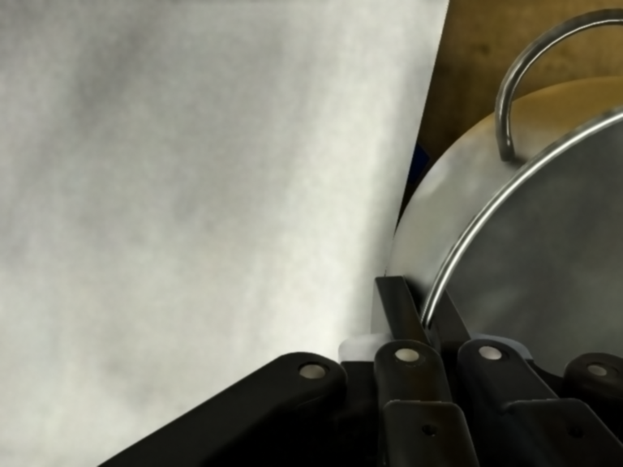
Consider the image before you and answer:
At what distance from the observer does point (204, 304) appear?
0.21 metres

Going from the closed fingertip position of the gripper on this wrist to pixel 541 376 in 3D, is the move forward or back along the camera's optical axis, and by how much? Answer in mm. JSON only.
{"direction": "back", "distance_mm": 43}

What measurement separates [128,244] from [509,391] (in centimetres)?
12.5

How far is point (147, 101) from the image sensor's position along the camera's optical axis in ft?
0.62

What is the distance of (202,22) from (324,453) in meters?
0.12

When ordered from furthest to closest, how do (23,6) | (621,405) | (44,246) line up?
(44,246), (23,6), (621,405)

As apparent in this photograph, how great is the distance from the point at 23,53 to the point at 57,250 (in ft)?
0.18

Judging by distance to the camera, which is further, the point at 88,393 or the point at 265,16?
the point at 88,393

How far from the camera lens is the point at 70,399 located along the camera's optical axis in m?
0.21

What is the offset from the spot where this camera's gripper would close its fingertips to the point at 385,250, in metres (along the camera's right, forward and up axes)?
(-0.002, 0.023, 0.015)

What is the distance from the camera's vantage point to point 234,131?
0.639 ft

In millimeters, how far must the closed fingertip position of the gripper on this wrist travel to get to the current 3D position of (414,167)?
53

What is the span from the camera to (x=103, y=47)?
0.18 meters

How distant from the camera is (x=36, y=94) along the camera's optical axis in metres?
0.18

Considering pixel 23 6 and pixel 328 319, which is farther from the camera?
pixel 328 319

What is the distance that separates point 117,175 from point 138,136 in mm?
13

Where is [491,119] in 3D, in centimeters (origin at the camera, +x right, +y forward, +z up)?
(4.5, 17.3, 2.9)

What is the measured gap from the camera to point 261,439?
0.10 meters

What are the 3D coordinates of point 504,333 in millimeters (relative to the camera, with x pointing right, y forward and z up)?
(58, 208, -30)

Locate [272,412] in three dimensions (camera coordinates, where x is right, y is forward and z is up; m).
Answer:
(-0.006, 0.107, -0.028)

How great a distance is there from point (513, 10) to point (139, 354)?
15.0 centimetres

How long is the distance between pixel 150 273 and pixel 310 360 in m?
0.10

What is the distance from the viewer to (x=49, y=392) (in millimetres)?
211

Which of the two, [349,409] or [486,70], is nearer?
[349,409]

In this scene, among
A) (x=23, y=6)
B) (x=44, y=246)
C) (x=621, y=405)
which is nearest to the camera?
(x=621, y=405)

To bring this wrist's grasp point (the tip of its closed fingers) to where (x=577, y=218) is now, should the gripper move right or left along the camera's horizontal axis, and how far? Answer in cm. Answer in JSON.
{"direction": "right", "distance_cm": 5.3}

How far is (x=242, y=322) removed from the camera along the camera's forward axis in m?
0.21
